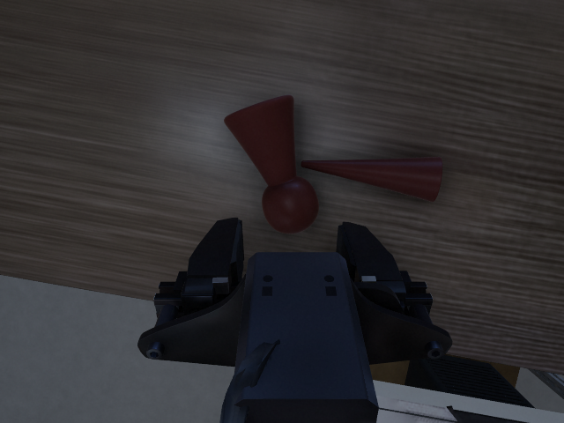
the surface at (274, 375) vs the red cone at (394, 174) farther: the red cone at (394, 174)
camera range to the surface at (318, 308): 97 mm
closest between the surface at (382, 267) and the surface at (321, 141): the surface at (382, 267)
